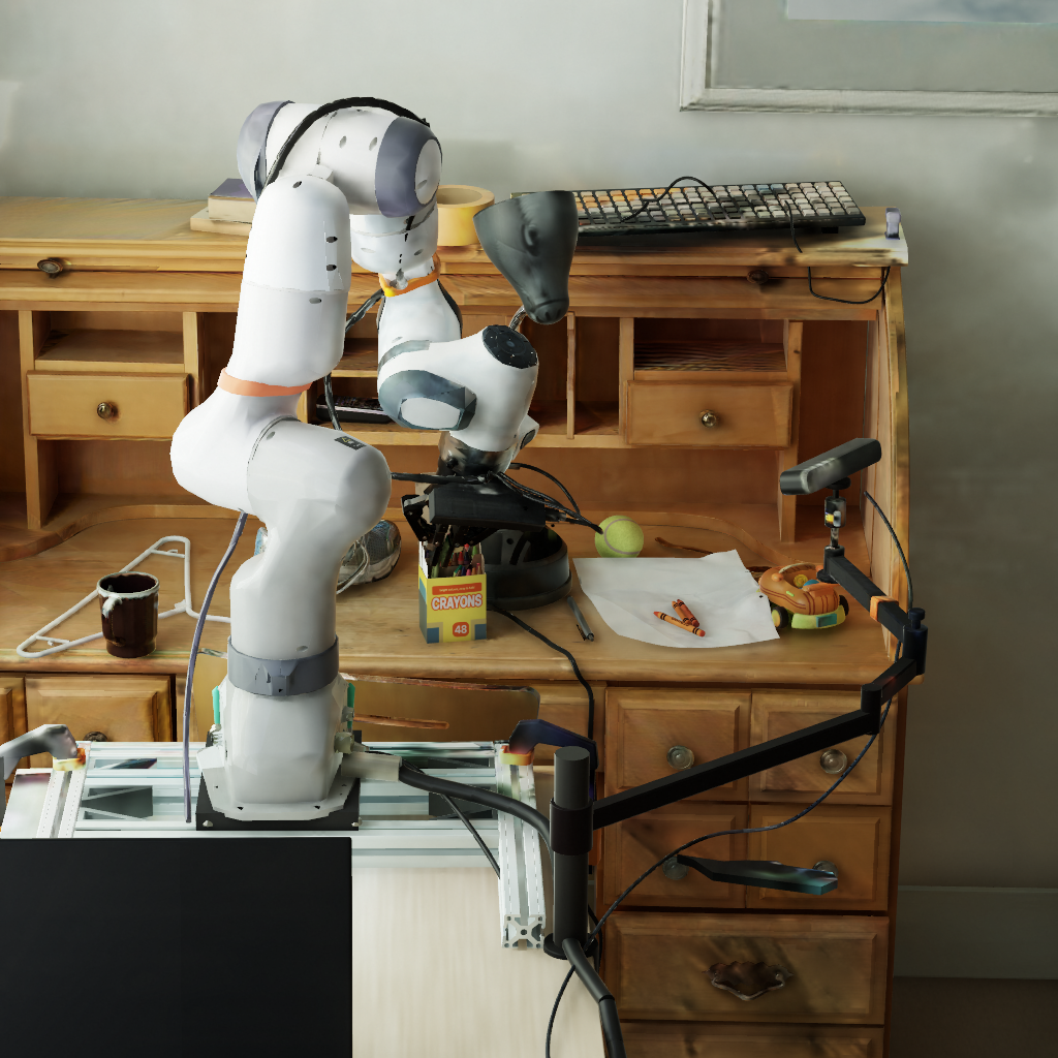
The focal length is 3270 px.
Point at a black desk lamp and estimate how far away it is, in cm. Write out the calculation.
Location: (529, 248)
Edges: (520, 196), (552, 323)
Size in the image = √((552 − 520)² + (323 − 196)²) = 131 px
Physical size ≈ 15.6 cm
Distance = focal length × physical size / size in the image = 3270 × 15.6 / 131 = 389.4 cm
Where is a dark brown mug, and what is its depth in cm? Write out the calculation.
Location: (141, 613)
Edges: (128, 571), (128, 658)
Size in the image = 658 − 571 = 87 px
Physical size ≈ 10.8 cm
Distance = focal length × physical size / size in the image = 3270 × 10.8 / 87 = 405.9 cm
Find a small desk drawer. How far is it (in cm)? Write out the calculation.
Location: (714, 401)
Edges: (626, 412), (791, 414)
Size in the image = √((791 − 626)² + (414 − 412)²) = 165 px
Physical size ≈ 20.9 cm
Distance = focal length × physical size / size in the image = 3270 × 20.9 / 165 = 414.2 cm
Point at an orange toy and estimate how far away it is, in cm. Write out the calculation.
Location: (825, 608)
Edges: (766, 596), (842, 596)
Size in the image = 842 − 766 = 76 px
Physical size ≈ 9.4 cm
Distance = focal length × physical size / size in the image = 3270 × 9.4 / 76 = 404.4 cm
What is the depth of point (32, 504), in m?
4.238
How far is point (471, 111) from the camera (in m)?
4.263
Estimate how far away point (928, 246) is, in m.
4.311
